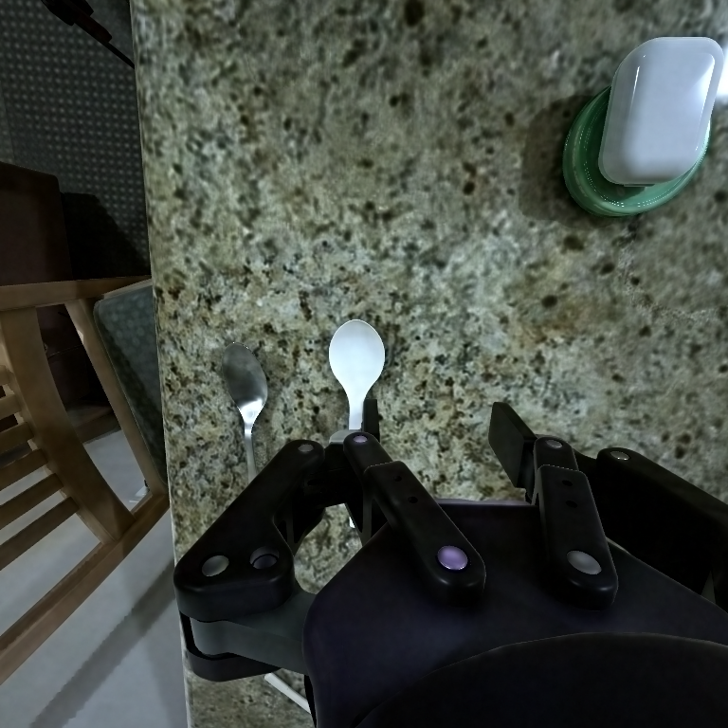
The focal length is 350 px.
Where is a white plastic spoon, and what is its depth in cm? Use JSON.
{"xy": [350, 349], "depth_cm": 23.4}
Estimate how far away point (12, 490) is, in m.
0.87
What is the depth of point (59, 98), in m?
1.05
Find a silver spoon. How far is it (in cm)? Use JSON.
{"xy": [250, 377], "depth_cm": 24.6}
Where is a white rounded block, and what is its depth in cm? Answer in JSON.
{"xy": [686, 83], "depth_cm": 15.8}
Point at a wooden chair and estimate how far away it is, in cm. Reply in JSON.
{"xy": [119, 363], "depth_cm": 61.3}
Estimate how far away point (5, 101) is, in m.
1.06
